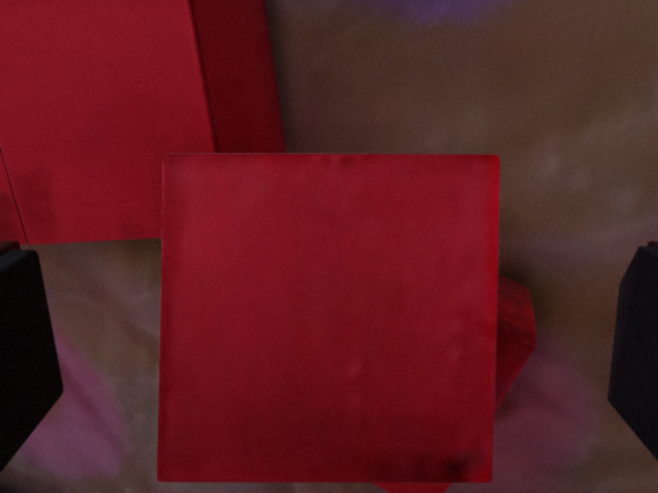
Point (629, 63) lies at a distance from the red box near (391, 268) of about 11.6 cm.
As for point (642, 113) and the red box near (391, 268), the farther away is point (642, 113).
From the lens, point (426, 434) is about 10.6 cm away.
